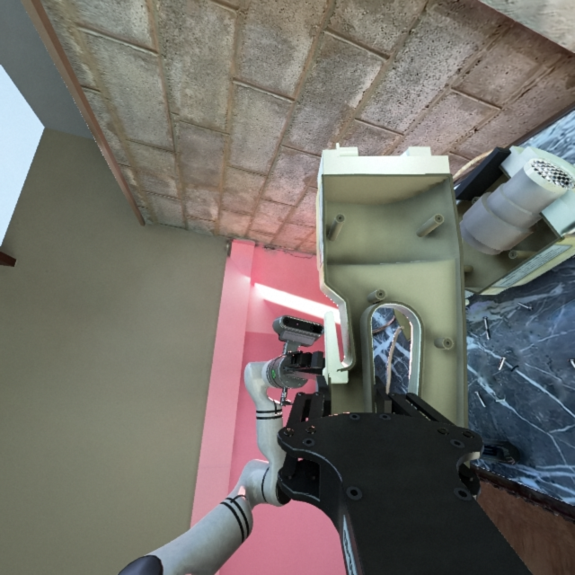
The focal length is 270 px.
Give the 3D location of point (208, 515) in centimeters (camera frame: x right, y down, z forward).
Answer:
(-13.0, 37.8, 44.7)

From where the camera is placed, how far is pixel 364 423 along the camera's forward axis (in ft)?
0.422

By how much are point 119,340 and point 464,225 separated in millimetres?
1852

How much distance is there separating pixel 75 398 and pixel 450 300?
1.945 metres

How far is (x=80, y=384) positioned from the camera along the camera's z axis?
60.07 inches

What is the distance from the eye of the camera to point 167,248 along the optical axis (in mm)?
1836

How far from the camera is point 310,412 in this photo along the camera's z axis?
0.143m

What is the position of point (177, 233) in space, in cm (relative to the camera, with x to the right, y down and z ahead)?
(-76.8, -38.0, 188.0)

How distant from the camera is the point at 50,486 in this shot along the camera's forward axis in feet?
4.570

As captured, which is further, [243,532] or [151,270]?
[151,270]

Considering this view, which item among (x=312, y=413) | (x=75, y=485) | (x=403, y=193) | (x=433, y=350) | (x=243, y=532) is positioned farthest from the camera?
(x=75, y=485)

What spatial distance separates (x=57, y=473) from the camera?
1.412 m

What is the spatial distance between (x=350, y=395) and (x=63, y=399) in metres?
1.901

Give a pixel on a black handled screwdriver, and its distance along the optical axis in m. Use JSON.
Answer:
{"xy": [490, 454], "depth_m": 0.266}

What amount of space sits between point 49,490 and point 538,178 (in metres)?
2.166

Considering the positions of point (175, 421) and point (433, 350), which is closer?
point (433, 350)

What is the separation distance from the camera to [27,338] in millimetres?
1501

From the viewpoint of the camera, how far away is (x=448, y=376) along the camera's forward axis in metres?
0.185
